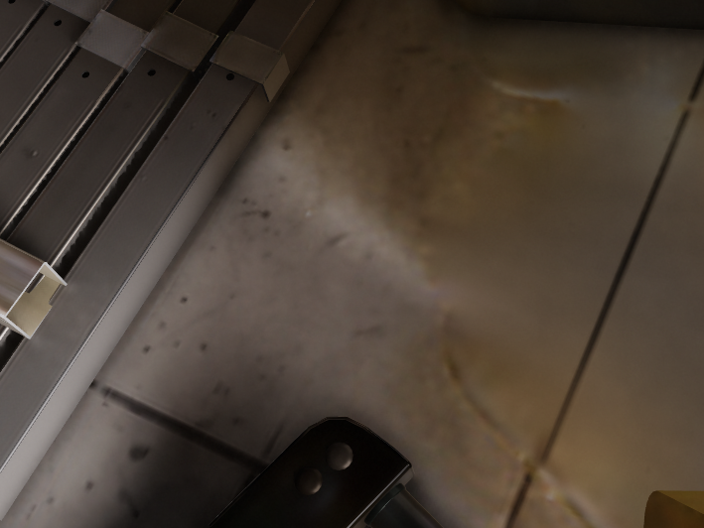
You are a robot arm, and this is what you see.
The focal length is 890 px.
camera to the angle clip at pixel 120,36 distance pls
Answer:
37.4 cm
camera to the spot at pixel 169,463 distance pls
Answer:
33.3 cm
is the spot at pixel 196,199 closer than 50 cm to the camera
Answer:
Yes
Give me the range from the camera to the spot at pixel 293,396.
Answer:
33.7 cm
